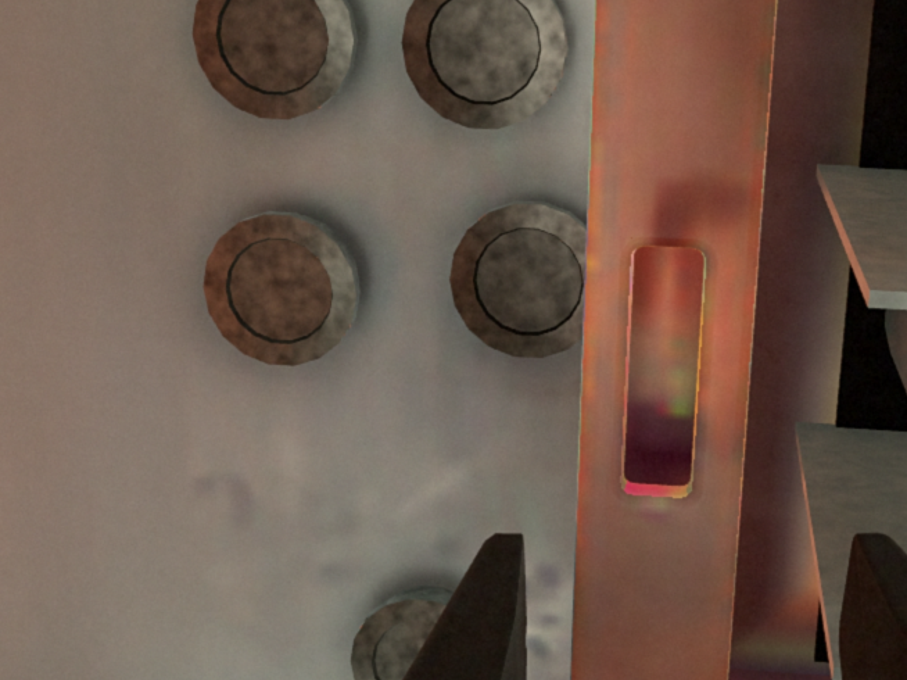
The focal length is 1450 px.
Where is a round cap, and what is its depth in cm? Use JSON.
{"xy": [297, 61], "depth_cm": 21.3}
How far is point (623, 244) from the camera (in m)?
0.121
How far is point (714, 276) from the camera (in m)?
0.121
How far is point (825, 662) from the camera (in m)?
0.235
